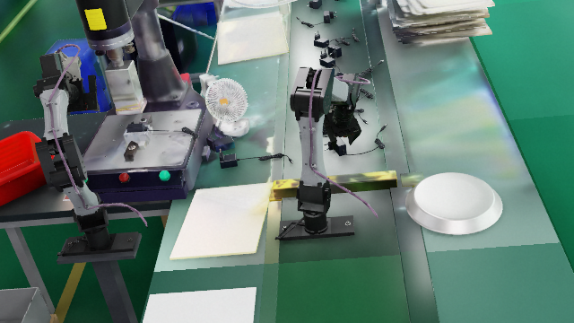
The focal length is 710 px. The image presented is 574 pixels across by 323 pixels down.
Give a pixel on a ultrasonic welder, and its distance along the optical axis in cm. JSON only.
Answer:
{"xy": [116, 36], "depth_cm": 207.9}

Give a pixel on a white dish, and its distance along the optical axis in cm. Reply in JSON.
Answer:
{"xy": [460, 196], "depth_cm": 197.2}

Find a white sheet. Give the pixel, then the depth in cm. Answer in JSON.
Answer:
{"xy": [206, 223], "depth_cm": 206.6}

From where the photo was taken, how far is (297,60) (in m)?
2.897

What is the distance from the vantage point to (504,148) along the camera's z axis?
220.5 cm

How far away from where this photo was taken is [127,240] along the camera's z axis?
80.15 inches

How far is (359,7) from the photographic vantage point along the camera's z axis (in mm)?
3270

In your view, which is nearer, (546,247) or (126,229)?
(546,247)

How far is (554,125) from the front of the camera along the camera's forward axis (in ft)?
11.859

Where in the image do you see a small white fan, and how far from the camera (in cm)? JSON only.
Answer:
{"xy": [228, 109], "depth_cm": 240.4}

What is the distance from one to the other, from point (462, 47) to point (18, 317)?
1.887 meters

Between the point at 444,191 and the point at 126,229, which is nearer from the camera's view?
the point at 444,191

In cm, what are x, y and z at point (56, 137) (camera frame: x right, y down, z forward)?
(-55.5, -5.7, 171.7)

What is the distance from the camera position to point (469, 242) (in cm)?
187.3

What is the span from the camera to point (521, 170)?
6.902 feet

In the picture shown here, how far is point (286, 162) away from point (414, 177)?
0.420 metres

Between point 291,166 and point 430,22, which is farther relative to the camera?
point 430,22

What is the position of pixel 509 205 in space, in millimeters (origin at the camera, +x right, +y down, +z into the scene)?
(617, 123, 1976)

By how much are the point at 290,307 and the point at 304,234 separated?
25.9 cm

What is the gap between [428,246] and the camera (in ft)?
6.173

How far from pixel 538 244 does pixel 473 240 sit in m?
0.161
